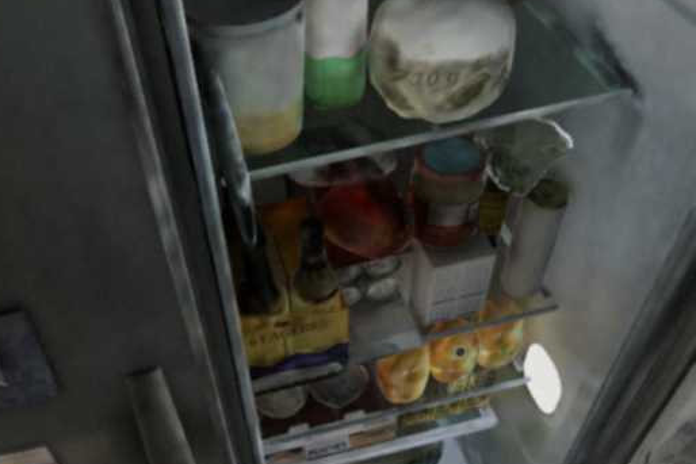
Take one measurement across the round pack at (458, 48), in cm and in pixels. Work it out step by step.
Physical size ≈ 12.9 cm
Endpoints: (367, 48), (514, 48)
Size in pixels = 514 − 367 = 147 px
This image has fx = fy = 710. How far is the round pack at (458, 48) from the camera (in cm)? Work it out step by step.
Distance = focal length × physical size / size in pixels = 710 × 12.9 / 147 = 62.3 cm
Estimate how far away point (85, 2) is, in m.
0.29
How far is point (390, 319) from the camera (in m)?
0.94
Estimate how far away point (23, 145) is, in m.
0.33
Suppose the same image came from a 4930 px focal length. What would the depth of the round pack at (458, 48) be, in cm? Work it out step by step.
Distance = focal length × physical size / size in pixels = 4930 × 12.9 / 147 = 432.6 cm
